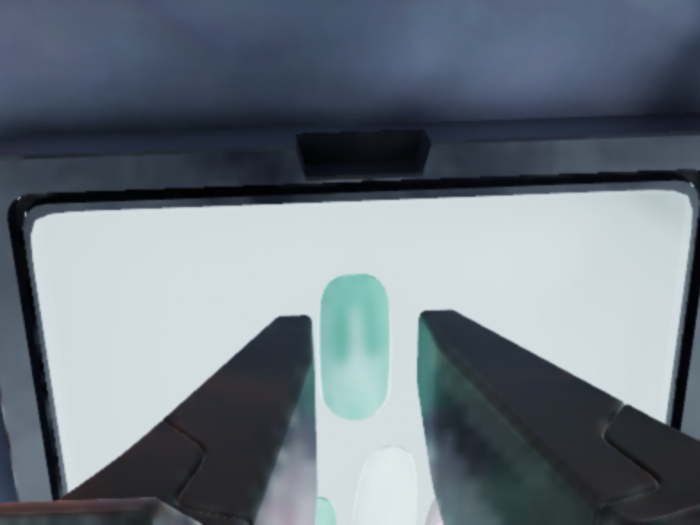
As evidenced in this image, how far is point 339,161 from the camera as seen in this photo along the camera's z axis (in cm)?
11.3

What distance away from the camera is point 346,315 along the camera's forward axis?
4.40 inches

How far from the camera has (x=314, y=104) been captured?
0.376 ft

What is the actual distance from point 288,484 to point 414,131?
0.052 metres

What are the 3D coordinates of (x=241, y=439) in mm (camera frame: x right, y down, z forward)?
(-8, 14, 72)

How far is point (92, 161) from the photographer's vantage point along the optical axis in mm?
105

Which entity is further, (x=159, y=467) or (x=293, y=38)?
(x=293, y=38)

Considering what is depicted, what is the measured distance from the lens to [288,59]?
4.42 inches

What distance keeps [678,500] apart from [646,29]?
71mm

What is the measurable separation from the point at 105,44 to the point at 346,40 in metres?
0.029

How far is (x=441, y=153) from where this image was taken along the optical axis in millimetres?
107

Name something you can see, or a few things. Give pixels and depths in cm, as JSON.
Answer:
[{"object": "green press-on nail", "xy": [366, 371], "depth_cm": 11.5}, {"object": "long pale press-on nail", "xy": [394, 486], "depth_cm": 12.2}]

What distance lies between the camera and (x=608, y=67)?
0.380 ft

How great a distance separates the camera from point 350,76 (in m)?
0.114

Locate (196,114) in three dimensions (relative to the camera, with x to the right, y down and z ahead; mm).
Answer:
(-19, -18, 114)

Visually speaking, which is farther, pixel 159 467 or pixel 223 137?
pixel 223 137
